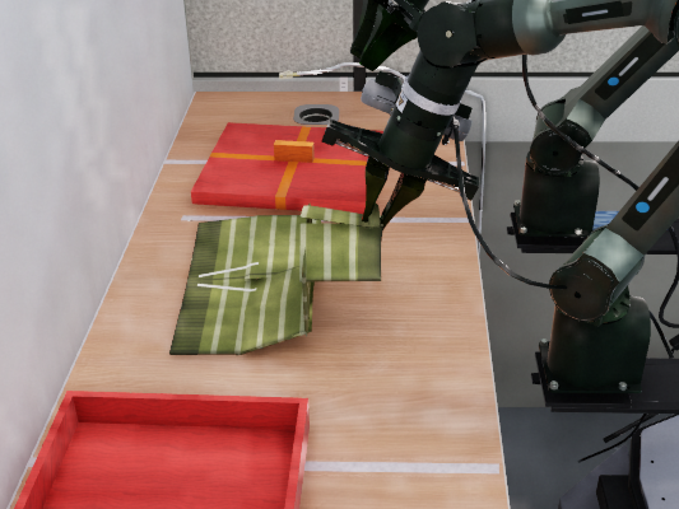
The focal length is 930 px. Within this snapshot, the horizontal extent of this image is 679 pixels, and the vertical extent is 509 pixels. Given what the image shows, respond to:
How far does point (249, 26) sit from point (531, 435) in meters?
1.014

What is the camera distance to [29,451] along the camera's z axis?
90.1 cm

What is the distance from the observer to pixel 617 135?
1643 millimetres

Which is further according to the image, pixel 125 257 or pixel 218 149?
pixel 218 149

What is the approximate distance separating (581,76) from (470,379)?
0.799m

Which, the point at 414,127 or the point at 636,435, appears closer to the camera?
the point at 414,127

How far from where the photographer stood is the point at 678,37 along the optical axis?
71.6 centimetres

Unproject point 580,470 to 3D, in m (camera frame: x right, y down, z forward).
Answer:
(0.481, 0.431, 1.859)

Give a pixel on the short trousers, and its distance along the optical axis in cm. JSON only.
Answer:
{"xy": [265, 307], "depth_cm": 106.4}

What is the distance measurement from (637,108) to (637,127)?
3.7cm

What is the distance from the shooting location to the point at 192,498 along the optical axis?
0.848m

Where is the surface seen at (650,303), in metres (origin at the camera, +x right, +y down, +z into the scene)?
(0.618, 0.098, 1.850)

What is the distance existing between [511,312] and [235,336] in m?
0.948

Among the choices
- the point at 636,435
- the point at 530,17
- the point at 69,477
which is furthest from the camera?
the point at 636,435

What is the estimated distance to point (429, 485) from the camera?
33.93 inches

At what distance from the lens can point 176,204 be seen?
1.292m

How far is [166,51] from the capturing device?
4.606 ft

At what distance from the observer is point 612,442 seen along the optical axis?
1922mm
